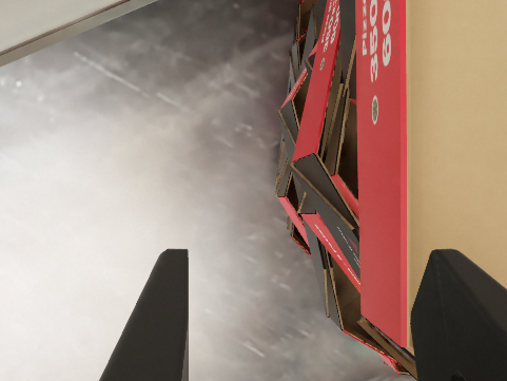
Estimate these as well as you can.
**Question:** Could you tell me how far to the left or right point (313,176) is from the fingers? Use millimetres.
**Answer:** Right by 43 millimetres

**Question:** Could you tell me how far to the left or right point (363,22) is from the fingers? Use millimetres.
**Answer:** Right by 23 millimetres

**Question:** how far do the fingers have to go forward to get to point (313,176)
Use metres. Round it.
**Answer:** 0.19 metres

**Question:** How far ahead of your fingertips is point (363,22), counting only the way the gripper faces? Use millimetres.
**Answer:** 80 millimetres

